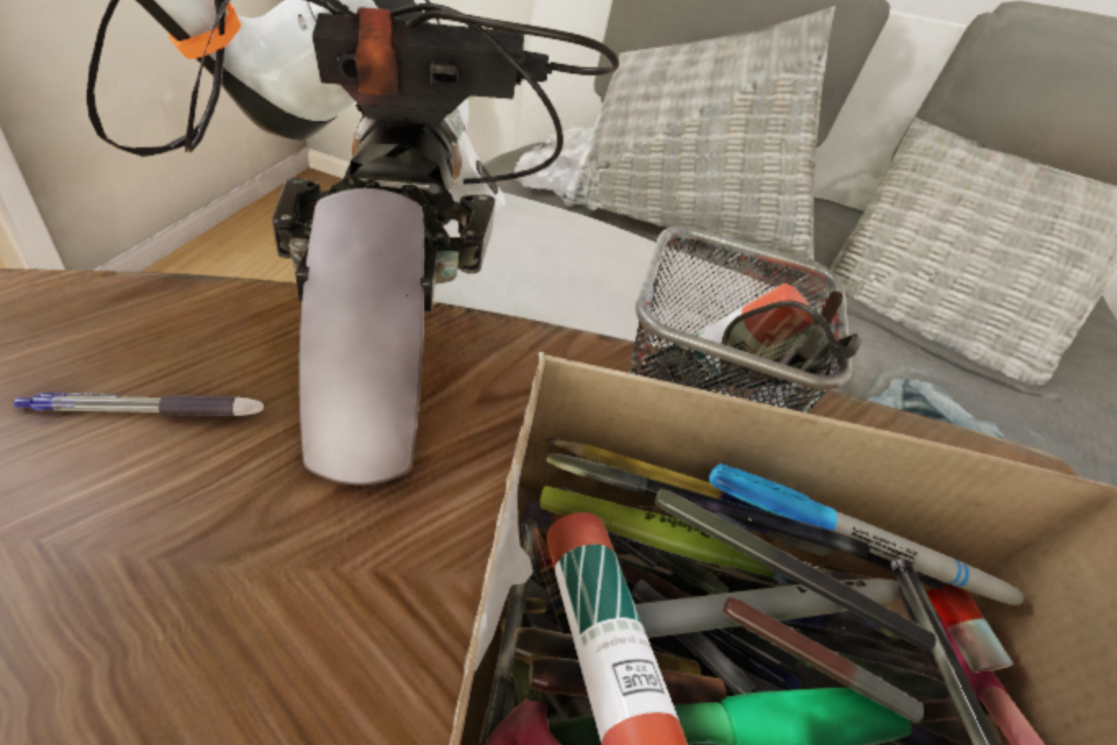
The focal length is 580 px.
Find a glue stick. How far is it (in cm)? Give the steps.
Position in the image: (615, 670)
Edge pixels: (578, 512), (635, 715)
Apparent span = √((635 - 578)² + (715 - 512)²) = 211 px
Physical span ≈ 7.5 cm
Distance = focal length · physical span / apparent span = 580 · 7.5 / 211 = 20.6 cm
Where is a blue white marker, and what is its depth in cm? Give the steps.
Position in the image: (922, 554)
Edge pixels: (837, 525), (1023, 600)
Apparent span = √((1023 - 837)² + (600 - 525)²) = 201 px
Physical span ≈ 8.2 cm
Distance = focal length · physical span / apparent span = 580 · 8.2 / 201 = 23.7 cm
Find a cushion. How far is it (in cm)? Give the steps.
Position in the image: (931, 269)
Edge pixels: (938, 341), (1028, 160)
Apparent span = √((1028 - 938)² + (341 - 160)²) = 202 px
Physical span ≈ 42.7 cm
Distance = focal length · physical span / apparent span = 580 · 42.7 / 202 = 122.6 cm
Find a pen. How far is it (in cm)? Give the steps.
Position in the image: (184, 406)
Edge pixels: (14, 401), (263, 407)
Apparent span = √((263 - 14)² + (407 - 401)²) = 249 px
Physical span ≈ 14.2 cm
Distance = focal length · physical span / apparent span = 580 · 14.2 / 249 = 33.1 cm
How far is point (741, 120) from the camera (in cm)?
117.9
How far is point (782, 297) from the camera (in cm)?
31.4
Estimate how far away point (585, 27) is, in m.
1.677
